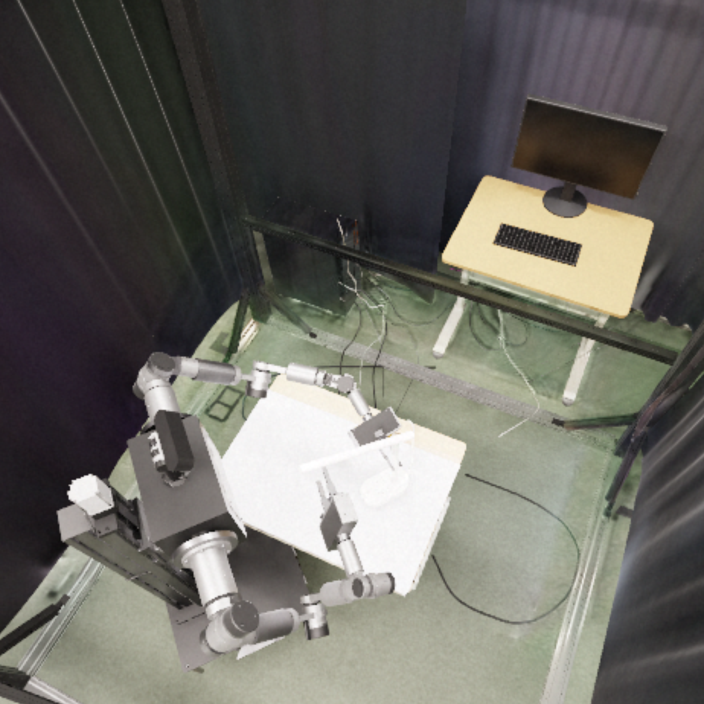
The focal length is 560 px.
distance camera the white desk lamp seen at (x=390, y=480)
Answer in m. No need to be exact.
The white desk lamp seen at (x=390, y=480) lies at roughly 1.9 meters from the camera.
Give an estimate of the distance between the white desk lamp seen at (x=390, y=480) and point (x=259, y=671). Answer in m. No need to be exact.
From the white desk lamp seen at (x=390, y=480) to point (x=259, y=671) it is 1.0 meters.
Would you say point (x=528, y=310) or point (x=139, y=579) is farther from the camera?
Ranking point (x=528, y=310) and point (x=139, y=579) by depth, the farther comes out as point (x=528, y=310).
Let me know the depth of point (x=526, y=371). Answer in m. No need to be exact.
The distance between the lens and point (x=526, y=371) is 2.9 meters.
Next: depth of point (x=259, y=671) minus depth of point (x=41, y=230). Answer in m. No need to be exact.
The difference in camera distance, point (x=259, y=671) minus point (x=41, y=230), is 0.4 meters.
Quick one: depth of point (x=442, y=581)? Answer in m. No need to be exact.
The distance from the camera to point (x=442, y=581) is 2.3 meters.
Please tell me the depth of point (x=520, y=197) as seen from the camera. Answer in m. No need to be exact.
The depth at point (x=520, y=197) is 2.6 meters.
